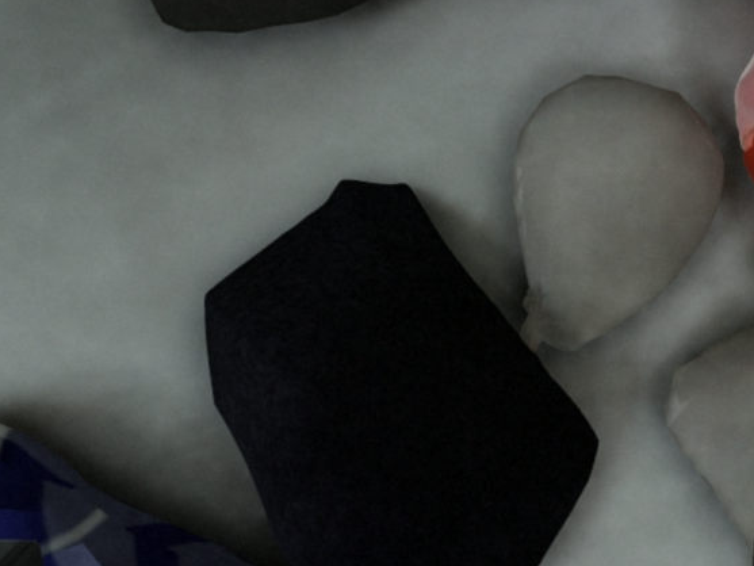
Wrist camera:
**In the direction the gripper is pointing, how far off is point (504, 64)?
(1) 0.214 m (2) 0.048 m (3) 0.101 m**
3

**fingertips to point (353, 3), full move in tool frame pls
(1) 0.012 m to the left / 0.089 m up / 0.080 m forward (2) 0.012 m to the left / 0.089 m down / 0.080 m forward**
1

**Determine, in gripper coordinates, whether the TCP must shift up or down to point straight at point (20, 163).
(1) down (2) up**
2

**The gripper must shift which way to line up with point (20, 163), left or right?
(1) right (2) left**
2

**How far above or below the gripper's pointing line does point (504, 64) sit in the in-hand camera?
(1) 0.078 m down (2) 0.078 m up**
2

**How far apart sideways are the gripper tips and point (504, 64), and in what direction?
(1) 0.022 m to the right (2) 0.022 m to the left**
1

